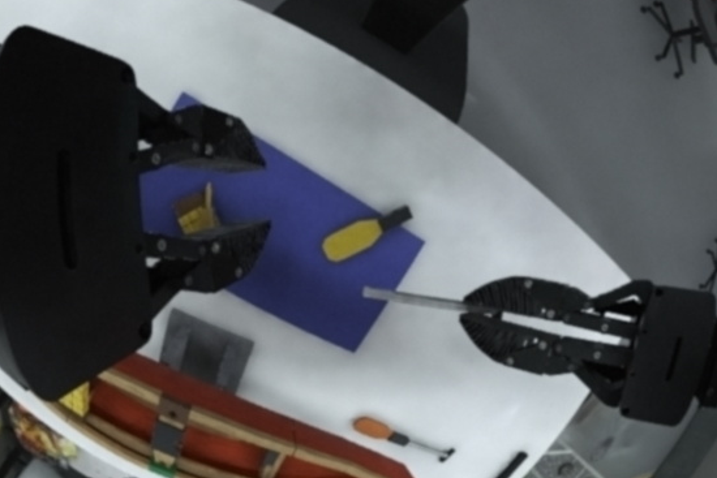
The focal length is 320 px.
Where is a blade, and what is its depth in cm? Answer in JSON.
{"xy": [361, 237], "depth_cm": 27.5}
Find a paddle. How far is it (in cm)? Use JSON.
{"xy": [380, 429], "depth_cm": 31.4}
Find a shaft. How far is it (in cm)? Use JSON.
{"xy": [419, 301], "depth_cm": 22.1}
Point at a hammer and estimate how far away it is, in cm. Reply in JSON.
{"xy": [510, 469], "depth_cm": 38.8}
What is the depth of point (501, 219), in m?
0.32
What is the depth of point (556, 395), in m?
0.40
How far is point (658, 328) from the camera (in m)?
0.11
